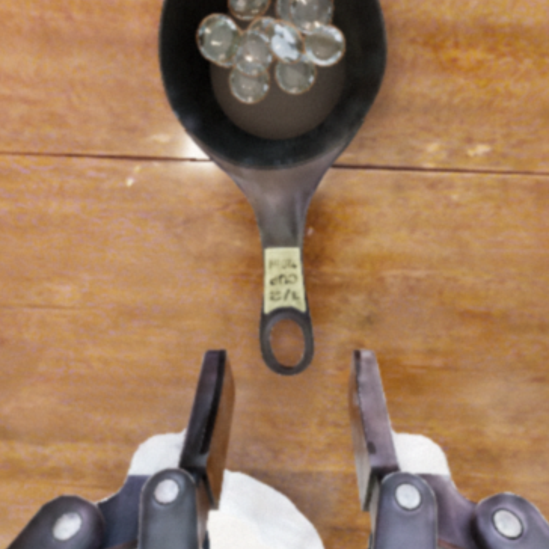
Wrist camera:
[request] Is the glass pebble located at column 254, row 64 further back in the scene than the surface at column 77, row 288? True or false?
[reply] false
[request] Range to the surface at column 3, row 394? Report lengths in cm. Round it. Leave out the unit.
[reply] 25
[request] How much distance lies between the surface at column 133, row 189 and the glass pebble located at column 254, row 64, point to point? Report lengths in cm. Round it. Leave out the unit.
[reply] 8
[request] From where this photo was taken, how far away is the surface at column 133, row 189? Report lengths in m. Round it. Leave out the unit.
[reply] 0.22
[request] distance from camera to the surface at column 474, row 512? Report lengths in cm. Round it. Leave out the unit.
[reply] 9
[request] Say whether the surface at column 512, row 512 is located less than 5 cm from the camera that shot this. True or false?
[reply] false
